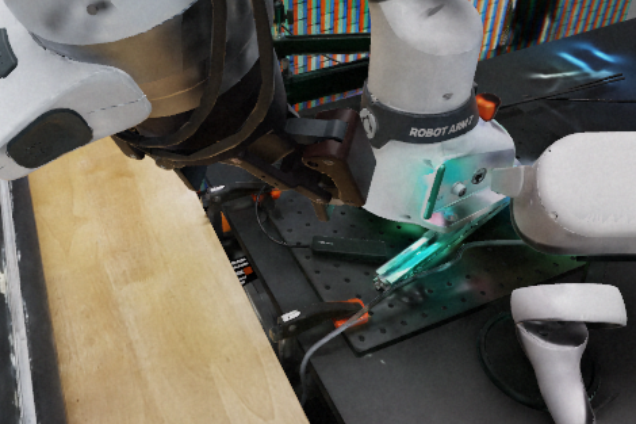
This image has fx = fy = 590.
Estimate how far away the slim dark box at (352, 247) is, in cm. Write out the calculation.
True size ~ 8.7 cm
Edge pixels: (311, 244), (385, 251)
Size in the image = sqrt((385 - 311)**2 + (251 - 244)**2) = 74 px
Depth = focal length * true size / size in the image = 590 * 8.7 / 74 = 69.4 cm
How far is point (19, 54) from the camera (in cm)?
21.0
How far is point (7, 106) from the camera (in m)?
0.207
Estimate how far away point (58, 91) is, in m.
0.197
